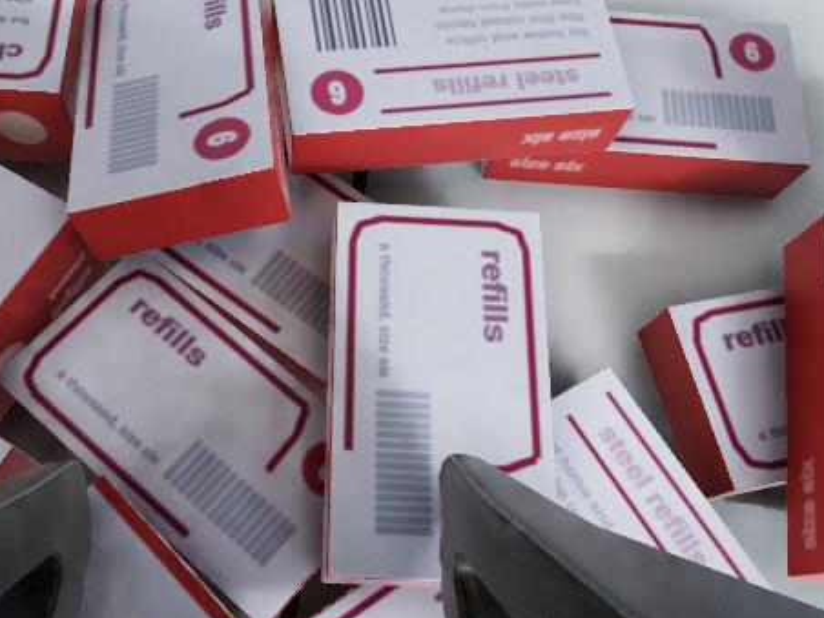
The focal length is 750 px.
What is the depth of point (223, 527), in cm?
12.8
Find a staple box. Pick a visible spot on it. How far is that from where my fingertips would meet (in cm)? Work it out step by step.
Where the fingertips would meet: pixel (263, 492), depth ≈ 11.0 cm
Staple box: pixel (708, 354), depth ≈ 14.1 cm
Forward = object depth - fingertip depth = 14.1 - 11.0 = 3.1 cm
Right of the fingertips ≈ 8.2 cm
Down from the fingertips ≈ -2.2 cm
Total distance = sqrt(forward^2 + right^2 + down^2) = sqrt(3.1^2 + 8.2^2 + (-2.2)^2) = 9.0 cm
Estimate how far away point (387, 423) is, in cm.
12.1
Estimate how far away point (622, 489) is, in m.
0.133
